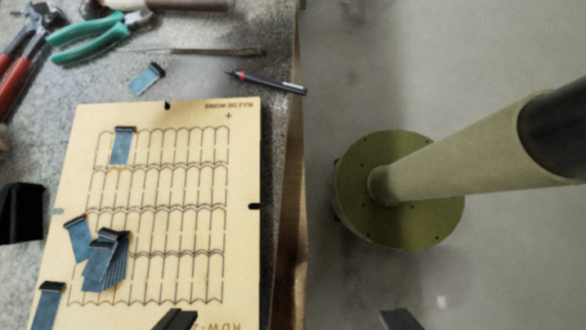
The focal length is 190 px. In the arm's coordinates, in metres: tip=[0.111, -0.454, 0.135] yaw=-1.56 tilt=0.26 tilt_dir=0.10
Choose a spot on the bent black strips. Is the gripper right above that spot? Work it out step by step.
Bent black strips: at (29, 216)
Going straight down, the gripper lands at: (294, 246)
Offset right in the image: about -0.328 m
Offset up in the image: about 0.043 m
Image right, in the arm's axes = (cos(yaw), sin(yaw)) = (cos(-1.56), sin(-1.56)) = (0.011, -1.000)
Image up, in the arm's axes = (-sin(yaw), cos(yaw)) = (1.000, 0.011)
Move = offset right * image right + offset up * image up = -0.328 * (0.011, -1.000) + 0.043 * (1.000, 0.011) = (0.039, 0.328) m
New position = tip + move = (0.111, -0.454) + (0.039, 0.328) = (0.150, -0.126) m
Distance to move = sqrt(0.039^2 + 0.328^2) = 0.330 m
Lined up (within 0.02 m)? 0.330 >= 0.02, so no
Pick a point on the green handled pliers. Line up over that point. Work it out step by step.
Green handled pliers: at (118, 31)
Going straight down, the gripper lands at: (294, 246)
Offset right in the image: about -0.264 m
Offset up in the image: about 0.316 m
Image right, in the arm's axes = (cos(yaw), sin(yaw)) = (cos(-1.56), sin(-1.56)) = (0.011, -1.000)
Image up, in the arm's axes = (-sin(yaw), cos(yaw)) = (1.000, 0.011)
Move = offset right * image right + offset up * image up = -0.264 * (0.011, -1.000) + 0.316 * (1.000, 0.011) = (0.313, 0.267) m
New position = tip + move = (0.111, -0.454) + (0.313, 0.267) = (0.424, -0.187) m
Distance to move = sqrt(0.313^2 + 0.267^2) = 0.411 m
Already lined up (within 0.02 m)? 0.411 >= 0.02, so no
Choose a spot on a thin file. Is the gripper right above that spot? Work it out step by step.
Thin file: at (131, 50)
Going straight down, the gripper lands at: (294, 246)
Offset right in the image: about -0.250 m
Offset up in the image: about 0.294 m
Image right, in the arm's axes = (cos(yaw), sin(yaw)) = (cos(-1.56), sin(-1.56)) = (0.011, -1.000)
Image up, in the arm's axes = (-sin(yaw), cos(yaw)) = (1.000, 0.011)
Move = offset right * image right + offset up * image up = -0.250 * (0.011, -1.000) + 0.294 * (1.000, 0.011) = (0.291, 0.253) m
New position = tip + move = (0.111, -0.454) + (0.291, 0.253) = (0.402, -0.201) m
Distance to move = sqrt(0.291^2 + 0.253^2) = 0.386 m
Lined up (within 0.02 m)? 0.386 >= 0.02, so no
